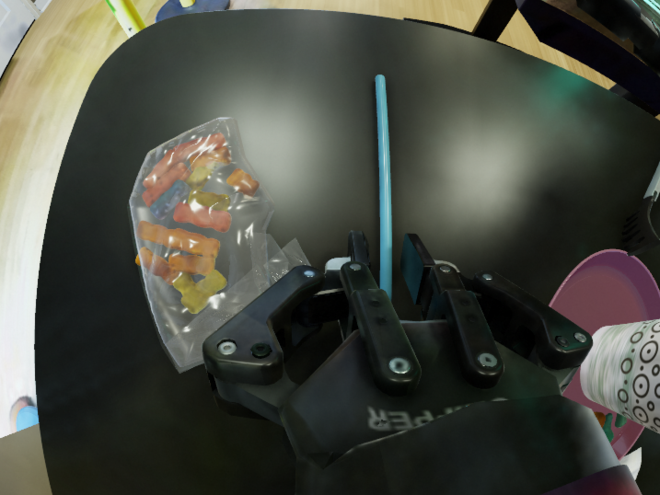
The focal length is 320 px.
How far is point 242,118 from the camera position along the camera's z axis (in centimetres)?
19.8

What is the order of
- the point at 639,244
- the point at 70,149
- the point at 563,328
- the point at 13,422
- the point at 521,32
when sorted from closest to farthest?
the point at 563,328, the point at 639,244, the point at 70,149, the point at 13,422, the point at 521,32

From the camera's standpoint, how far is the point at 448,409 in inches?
2.77

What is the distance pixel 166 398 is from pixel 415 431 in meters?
0.183

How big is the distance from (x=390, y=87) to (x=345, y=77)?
3.3 centimetres

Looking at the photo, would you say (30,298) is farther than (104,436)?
Yes

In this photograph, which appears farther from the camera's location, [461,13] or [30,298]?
[461,13]

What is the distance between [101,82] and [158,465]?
0.301m

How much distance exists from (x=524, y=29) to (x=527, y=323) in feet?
5.663

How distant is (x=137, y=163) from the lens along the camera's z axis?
191 millimetres

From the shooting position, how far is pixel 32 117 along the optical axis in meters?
0.965

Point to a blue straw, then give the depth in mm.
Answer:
[384, 162], 190 mm

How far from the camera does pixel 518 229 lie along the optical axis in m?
0.194

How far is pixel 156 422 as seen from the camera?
6.54 inches

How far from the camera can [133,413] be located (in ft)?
0.544

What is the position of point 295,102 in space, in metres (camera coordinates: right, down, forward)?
(-0.023, -0.097, 0.201)

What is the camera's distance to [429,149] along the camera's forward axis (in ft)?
0.656

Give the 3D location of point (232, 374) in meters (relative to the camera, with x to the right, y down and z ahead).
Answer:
(-0.027, 0.035, 0.081)
